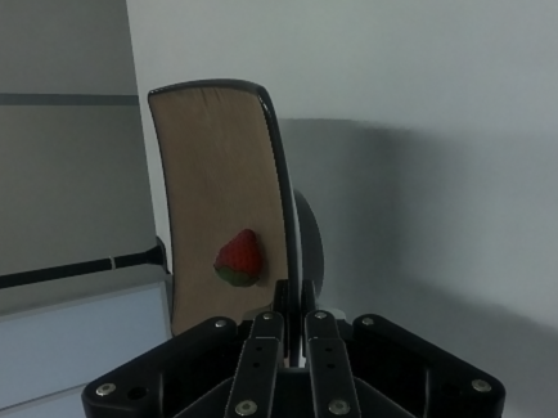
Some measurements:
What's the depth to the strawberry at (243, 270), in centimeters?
27.1 centimeters
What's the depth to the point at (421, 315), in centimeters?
27.6 centimeters
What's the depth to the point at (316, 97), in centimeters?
35.1 centimeters
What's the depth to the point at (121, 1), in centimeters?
133.5 centimeters
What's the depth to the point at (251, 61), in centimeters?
44.9 centimeters
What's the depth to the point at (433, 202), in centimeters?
25.4 centimeters
